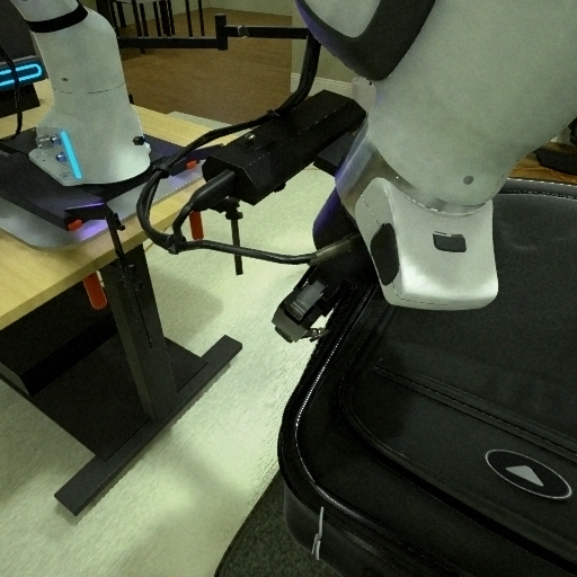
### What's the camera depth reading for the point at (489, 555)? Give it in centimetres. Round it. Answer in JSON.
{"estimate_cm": 28}

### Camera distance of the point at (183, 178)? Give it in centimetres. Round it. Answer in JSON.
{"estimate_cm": 84}

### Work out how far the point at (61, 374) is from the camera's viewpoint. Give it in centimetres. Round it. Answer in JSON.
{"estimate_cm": 128}

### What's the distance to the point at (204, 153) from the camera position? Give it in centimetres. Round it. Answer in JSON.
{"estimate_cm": 82}

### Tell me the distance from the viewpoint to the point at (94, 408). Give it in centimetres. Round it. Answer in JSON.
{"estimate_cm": 120}

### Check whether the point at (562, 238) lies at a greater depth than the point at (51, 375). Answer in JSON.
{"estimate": false}

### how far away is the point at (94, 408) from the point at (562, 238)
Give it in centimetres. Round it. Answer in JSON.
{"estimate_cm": 116}

